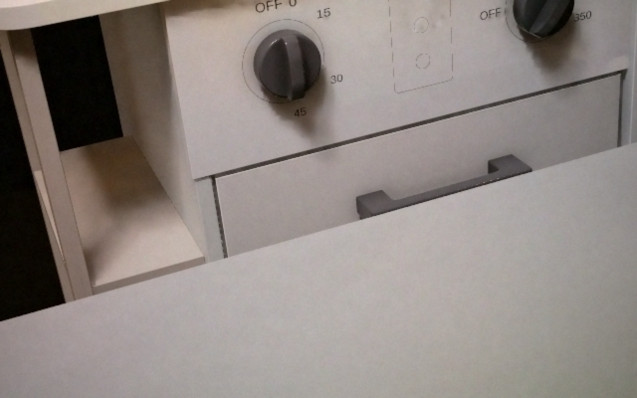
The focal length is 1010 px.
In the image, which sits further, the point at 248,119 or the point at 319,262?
the point at 248,119

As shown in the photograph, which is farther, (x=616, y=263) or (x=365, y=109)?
(x=365, y=109)

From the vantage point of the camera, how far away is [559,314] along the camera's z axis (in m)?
0.433

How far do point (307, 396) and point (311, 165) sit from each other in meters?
0.258

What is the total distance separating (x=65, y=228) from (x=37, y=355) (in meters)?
0.172

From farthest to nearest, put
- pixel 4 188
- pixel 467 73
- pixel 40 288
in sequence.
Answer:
pixel 4 188, pixel 40 288, pixel 467 73

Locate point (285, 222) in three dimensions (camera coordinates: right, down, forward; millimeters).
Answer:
(-22, 15, 649)

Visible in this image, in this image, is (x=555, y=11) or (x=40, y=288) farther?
(x=40, y=288)

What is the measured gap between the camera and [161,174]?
73.5 cm

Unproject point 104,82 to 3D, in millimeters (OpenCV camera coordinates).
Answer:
(-346, -189, 1623)

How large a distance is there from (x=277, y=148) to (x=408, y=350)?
0.766 feet

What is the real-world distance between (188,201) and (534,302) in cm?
28.1

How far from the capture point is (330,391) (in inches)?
15.84

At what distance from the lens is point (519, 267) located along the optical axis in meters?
0.469

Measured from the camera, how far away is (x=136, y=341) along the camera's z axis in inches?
17.55

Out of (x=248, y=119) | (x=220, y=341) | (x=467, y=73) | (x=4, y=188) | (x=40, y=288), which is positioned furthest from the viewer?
(x=4, y=188)

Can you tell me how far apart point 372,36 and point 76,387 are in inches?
11.72

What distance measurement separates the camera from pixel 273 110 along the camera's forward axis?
613 millimetres

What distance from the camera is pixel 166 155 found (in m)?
0.691

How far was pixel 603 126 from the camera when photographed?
715mm

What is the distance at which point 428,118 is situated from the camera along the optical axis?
2.156 ft

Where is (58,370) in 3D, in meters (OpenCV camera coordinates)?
(-0.112, 0.074, 0.432)

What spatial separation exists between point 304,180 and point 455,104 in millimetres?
112
